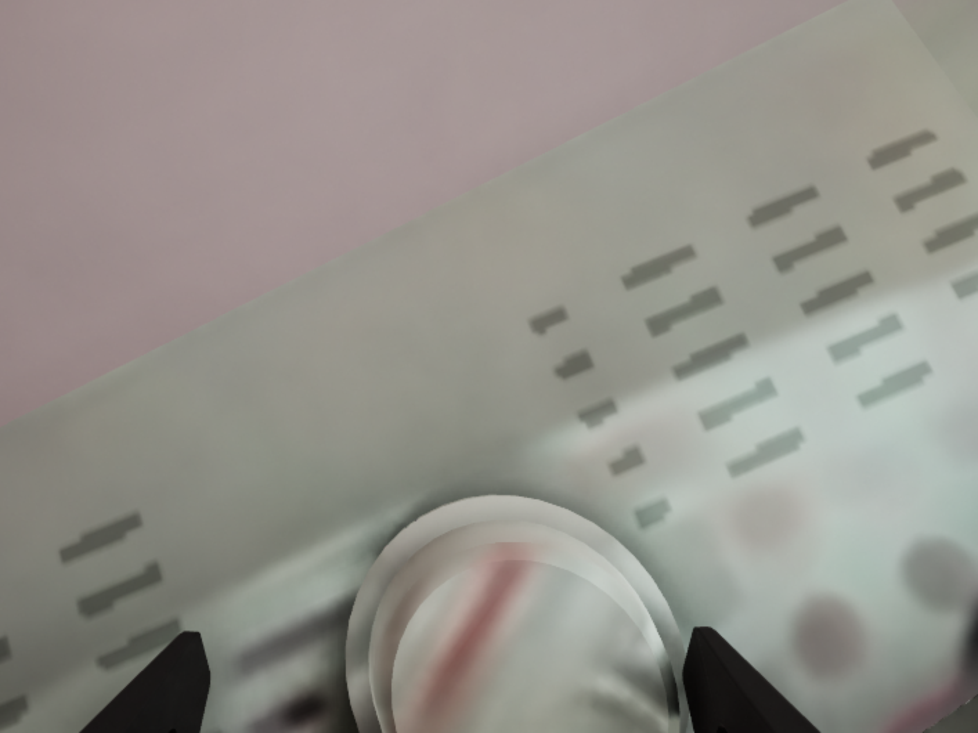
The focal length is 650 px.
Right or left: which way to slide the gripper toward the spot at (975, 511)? Right
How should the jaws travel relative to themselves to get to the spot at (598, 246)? 38 millimeters right, 52 millimeters up and 74 millimeters forward
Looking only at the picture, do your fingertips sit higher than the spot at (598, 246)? No
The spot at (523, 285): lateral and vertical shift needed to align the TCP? 19 millimeters right and 44 millimeters up
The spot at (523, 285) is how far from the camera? 159 millimeters
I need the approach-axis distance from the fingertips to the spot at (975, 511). 34 millimeters
